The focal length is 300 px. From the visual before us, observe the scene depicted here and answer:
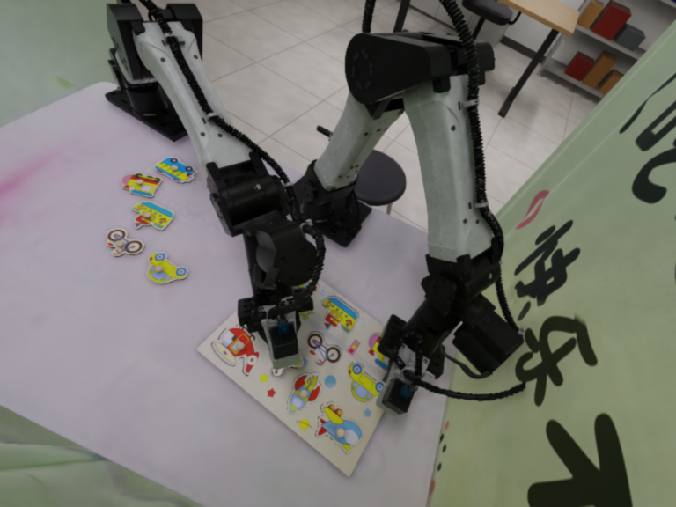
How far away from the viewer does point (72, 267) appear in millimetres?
542

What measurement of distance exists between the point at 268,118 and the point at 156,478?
198.0 cm

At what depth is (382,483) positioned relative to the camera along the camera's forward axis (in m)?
0.43

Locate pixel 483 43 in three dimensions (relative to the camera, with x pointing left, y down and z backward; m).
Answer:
(-0.139, -0.198, -0.270)

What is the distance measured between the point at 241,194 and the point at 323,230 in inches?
10.87

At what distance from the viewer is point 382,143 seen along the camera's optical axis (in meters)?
2.07

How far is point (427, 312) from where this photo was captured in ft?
1.32

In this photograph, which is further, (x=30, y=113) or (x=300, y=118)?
(x=300, y=118)

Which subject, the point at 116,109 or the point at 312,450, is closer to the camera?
the point at 312,450

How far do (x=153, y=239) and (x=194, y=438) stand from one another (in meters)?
0.35

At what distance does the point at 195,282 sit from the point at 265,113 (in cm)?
177.1

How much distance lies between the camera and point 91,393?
0.45 m

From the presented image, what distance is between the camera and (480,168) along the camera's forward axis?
0.28 meters

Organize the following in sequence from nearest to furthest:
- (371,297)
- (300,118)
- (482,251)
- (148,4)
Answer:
1. (482,251)
2. (148,4)
3. (371,297)
4. (300,118)

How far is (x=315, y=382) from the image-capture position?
1.607 feet

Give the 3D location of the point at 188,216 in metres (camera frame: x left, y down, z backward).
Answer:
(0.288, -0.072, -0.629)

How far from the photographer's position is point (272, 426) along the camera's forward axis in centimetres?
45.6

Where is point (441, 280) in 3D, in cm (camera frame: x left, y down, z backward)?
(-12.2, 3.1, -33.7)

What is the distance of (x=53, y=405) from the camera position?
0.44 m

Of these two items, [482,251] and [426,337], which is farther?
[426,337]

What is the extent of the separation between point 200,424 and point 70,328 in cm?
24.3

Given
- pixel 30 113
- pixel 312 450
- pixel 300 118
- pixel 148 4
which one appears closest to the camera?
pixel 148 4

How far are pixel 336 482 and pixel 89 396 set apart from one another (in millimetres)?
360
